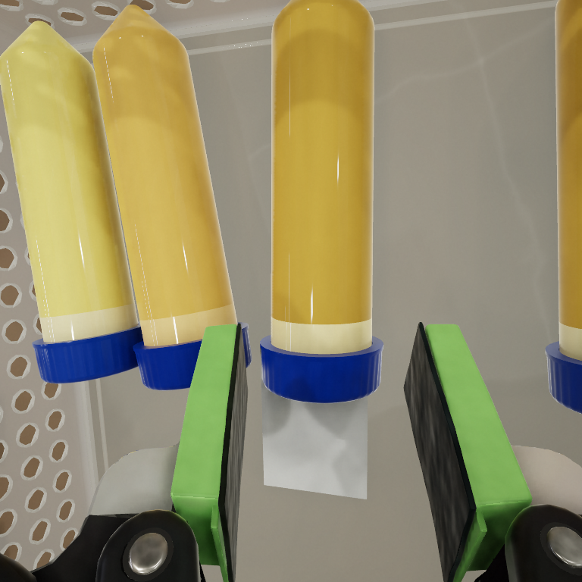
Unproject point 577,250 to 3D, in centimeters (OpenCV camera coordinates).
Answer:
(6.6, -0.9, 9.9)

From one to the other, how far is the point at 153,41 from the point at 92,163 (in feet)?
0.13

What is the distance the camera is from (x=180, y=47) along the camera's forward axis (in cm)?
12.2

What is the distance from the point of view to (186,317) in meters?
0.12

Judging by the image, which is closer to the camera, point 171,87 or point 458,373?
point 458,373

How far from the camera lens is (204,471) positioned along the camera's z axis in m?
0.06

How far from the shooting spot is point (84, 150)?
5.04 inches

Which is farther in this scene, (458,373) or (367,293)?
(367,293)

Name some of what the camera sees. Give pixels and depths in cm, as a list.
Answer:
- test tube (138,53): 11.4 cm

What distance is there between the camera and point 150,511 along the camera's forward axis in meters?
0.06

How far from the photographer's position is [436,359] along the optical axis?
80 mm

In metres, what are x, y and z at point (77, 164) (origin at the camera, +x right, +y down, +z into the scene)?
(-0.063, -0.037, 0.126)

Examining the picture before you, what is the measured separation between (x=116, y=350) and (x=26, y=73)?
8.3 centimetres

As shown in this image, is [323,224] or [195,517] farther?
[323,224]

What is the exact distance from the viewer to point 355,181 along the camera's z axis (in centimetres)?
10.6

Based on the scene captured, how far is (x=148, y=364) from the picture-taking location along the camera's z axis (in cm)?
11.9

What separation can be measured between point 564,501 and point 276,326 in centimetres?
7.2
